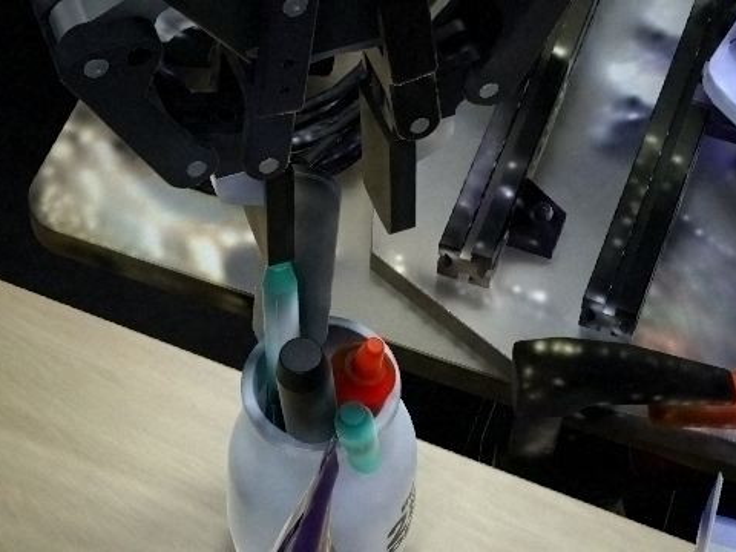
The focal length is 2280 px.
What's nearer the camera in this picture, the black marker at x=298, y=387 or the point at x=216, y=519? Answer in a sentence. -> It looks like the black marker at x=298, y=387 is nearer.
What's nearer the camera in this picture, the point at x=430, y=374 or the point at x=238, y=492? Answer in a sentence. -> It looks like the point at x=238, y=492 is nearer.
What's nearer the camera in this picture, the teal pen at x=365, y=462 or the point at x=183, y=404? Answer in a sentence. -> It looks like the teal pen at x=365, y=462 is nearer.
Work out how far the point at x=203, y=278 is from the camera's viewpoint. Answer in inches. Tell me briefly. -> About 37.0 inches from the camera.
what is distance of the point at x=578, y=316 to the camera
Answer in inches. Tell me briefly. -> Roughly 36.2 inches.
